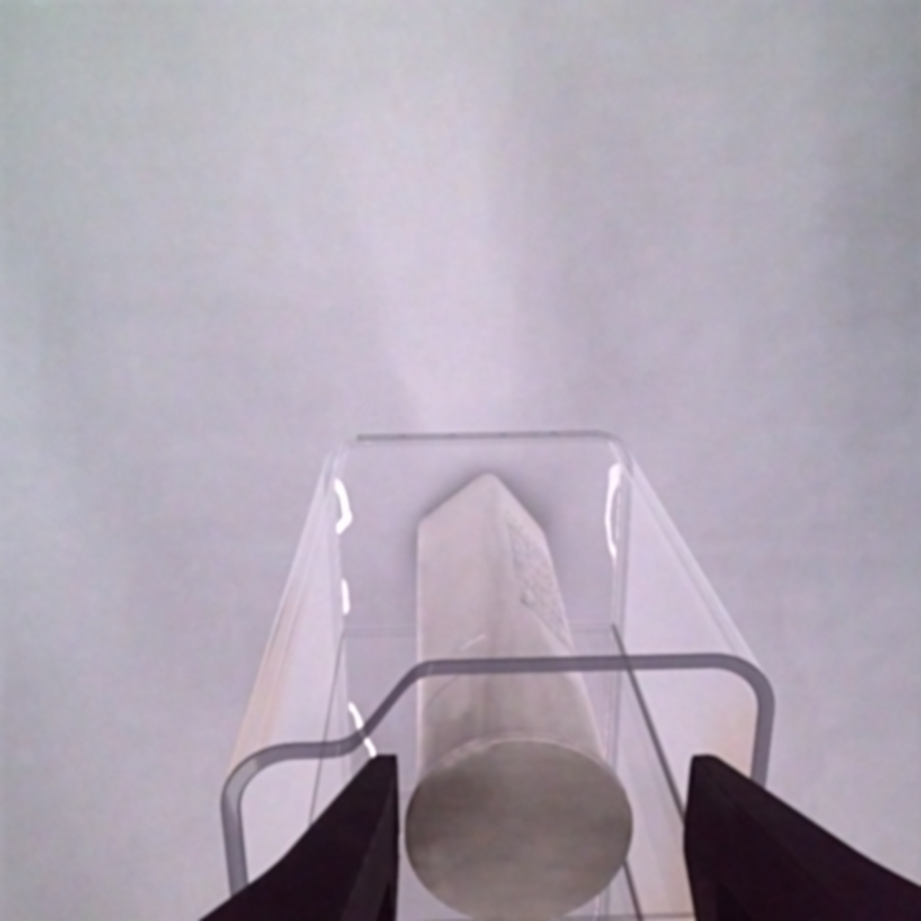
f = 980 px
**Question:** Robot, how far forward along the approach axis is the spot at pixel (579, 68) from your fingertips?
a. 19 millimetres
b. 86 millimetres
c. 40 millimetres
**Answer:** b.

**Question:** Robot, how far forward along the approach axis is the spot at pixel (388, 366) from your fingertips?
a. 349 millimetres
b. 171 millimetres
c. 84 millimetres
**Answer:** c.

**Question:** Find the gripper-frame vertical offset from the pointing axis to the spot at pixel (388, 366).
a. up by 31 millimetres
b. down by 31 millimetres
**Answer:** a.

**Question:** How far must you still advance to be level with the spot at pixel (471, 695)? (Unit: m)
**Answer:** 0.007 metres

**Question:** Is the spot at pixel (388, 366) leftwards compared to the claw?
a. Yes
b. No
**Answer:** a.

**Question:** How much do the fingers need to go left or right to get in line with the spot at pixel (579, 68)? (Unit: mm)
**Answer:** right by 11 millimetres

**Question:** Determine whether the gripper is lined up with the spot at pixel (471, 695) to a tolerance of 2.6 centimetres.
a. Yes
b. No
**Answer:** a.

